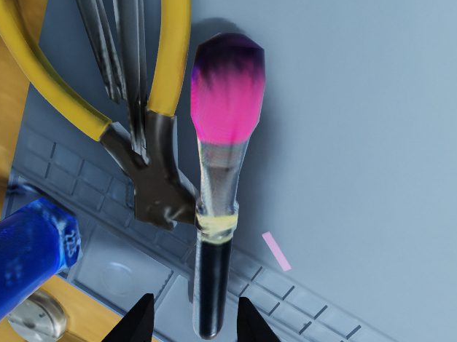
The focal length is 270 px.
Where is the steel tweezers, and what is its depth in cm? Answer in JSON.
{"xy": [132, 9], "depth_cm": 8.9}
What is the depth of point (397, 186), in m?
0.090
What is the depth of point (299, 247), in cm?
10.5
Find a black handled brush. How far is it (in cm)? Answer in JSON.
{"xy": [221, 75], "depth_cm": 7.2}
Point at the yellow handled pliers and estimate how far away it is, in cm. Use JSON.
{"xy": [164, 199], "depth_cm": 10.6}
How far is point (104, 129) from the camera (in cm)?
10.4
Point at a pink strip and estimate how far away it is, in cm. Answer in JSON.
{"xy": [285, 267], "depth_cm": 10.8}
